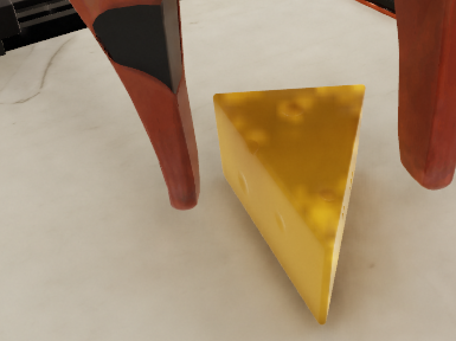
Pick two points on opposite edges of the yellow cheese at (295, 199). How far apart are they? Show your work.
Real span ≈ 6.4 cm
Edges: (289, 88), (302, 298)
Span in pixels = √((302 − 289)² + (298 − 88)²) = 210 px
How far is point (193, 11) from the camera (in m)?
0.323
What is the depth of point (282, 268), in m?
0.161
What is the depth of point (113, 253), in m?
0.171
